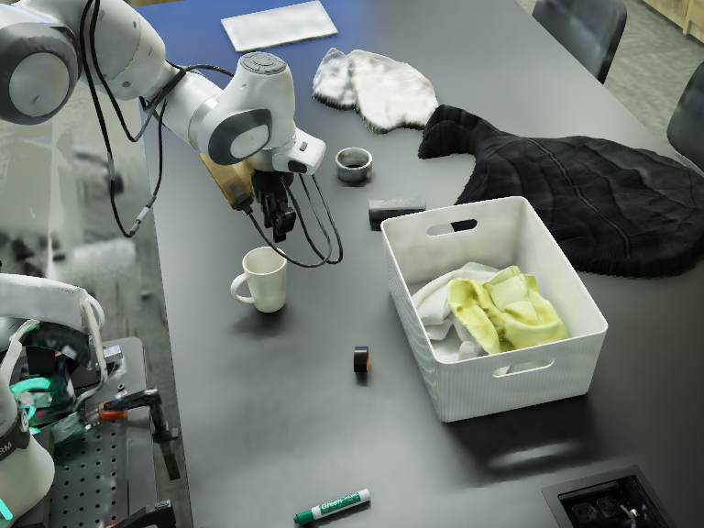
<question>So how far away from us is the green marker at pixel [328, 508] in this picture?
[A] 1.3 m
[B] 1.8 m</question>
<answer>[A]</answer>
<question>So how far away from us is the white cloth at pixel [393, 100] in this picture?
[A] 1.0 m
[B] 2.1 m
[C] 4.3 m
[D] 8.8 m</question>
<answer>[B]</answer>
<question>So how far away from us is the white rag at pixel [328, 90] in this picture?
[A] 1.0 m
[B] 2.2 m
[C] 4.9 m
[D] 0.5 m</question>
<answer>[B]</answer>
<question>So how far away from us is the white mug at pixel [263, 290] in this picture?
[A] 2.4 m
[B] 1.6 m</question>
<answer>[B]</answer>
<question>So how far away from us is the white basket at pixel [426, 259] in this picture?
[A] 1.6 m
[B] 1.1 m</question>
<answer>[A]</answer>
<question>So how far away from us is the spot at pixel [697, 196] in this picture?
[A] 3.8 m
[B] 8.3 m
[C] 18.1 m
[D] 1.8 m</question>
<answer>[D]</answer>
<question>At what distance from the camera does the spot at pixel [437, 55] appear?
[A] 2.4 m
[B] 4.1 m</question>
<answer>[A]</answer>
